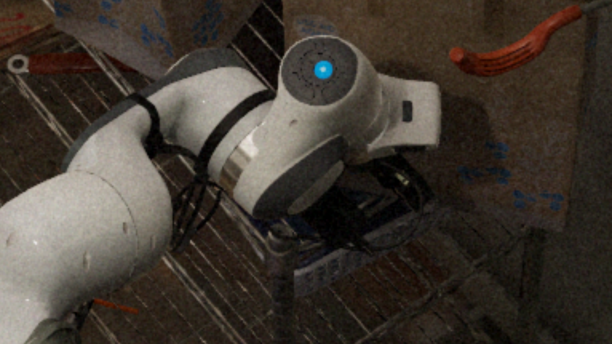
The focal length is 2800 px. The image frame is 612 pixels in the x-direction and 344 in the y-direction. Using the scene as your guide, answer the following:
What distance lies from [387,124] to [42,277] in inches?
18.52

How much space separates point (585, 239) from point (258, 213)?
1.11m

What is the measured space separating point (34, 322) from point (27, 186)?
1843 mm

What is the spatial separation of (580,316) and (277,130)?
1.31 m

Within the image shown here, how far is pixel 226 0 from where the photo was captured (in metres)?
3.02

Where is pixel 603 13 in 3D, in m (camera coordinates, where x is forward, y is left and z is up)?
(3.221, -0.341, 0.181)

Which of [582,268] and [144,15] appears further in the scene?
[582,268]

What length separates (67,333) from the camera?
232.6 cm

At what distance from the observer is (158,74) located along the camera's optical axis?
3.03 metres

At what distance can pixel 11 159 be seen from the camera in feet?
13.68

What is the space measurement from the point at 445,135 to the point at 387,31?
0.16 meters

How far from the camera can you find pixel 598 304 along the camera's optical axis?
3.71 metres

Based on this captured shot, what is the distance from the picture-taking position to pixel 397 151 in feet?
8.78

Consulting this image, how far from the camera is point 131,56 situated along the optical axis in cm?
303.8

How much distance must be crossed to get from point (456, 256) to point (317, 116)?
57.42 inches

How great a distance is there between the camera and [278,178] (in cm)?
256.0

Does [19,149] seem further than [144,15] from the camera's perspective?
Yes

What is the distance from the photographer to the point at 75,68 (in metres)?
3.37

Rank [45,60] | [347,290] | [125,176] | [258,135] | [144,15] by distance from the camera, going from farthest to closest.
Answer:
[347,290]
[45,60]
[144,15]
[258,135]
[125,176]

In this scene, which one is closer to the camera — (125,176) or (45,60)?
(125,176)

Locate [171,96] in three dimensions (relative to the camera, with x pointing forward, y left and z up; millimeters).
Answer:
(2565, 123, 69)

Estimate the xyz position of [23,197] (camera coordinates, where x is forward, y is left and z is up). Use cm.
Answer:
(235.0, 23.7, -2.1)

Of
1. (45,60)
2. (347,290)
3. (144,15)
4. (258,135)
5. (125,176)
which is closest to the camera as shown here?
(125,176)
